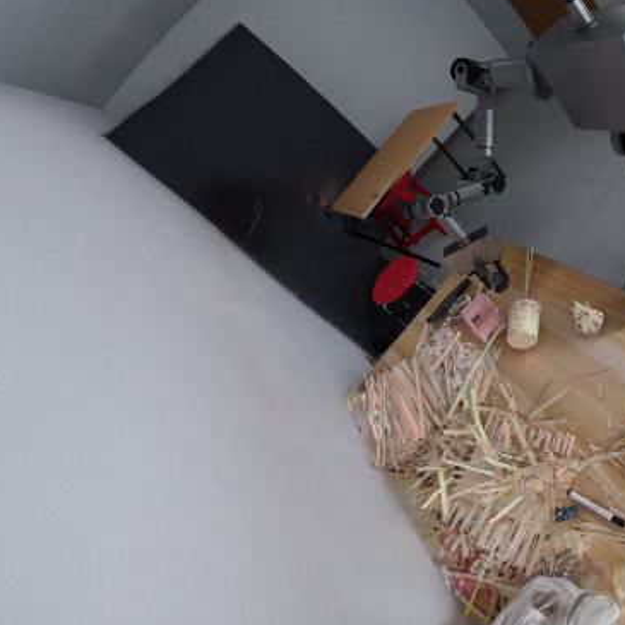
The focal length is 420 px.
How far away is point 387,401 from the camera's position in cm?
122.6

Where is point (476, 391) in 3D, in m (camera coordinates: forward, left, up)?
(1.000, -0.415, -0.203)

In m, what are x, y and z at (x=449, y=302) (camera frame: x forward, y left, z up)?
(1.293, -0.437, 0.033)

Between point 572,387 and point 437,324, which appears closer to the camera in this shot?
point 572,387

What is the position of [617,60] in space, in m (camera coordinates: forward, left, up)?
(0.538, -0.551, 0.485)

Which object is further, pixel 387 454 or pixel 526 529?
pixel 387 454

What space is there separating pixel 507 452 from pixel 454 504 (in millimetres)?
179

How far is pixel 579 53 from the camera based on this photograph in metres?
0.608

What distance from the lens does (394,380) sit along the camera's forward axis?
128.6 centimetres

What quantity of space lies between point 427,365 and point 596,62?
0.931m

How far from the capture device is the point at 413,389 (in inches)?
47.23

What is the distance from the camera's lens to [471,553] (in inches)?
29.67

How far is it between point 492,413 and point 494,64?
35.74 inches

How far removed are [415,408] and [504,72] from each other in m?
0.964

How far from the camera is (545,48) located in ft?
2.226

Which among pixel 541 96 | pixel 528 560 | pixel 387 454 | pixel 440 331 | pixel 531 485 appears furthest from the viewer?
pixel 440 331

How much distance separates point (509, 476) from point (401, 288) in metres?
1.477

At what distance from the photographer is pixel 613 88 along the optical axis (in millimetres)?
607

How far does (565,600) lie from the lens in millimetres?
501

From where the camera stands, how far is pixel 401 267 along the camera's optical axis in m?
2.289

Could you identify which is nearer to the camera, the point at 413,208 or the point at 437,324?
the point at 413,208

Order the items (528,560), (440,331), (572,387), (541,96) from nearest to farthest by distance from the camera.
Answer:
(528,560) < (572,387) < (541,96) < (440,331)

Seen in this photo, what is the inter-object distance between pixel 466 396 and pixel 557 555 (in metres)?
0.494
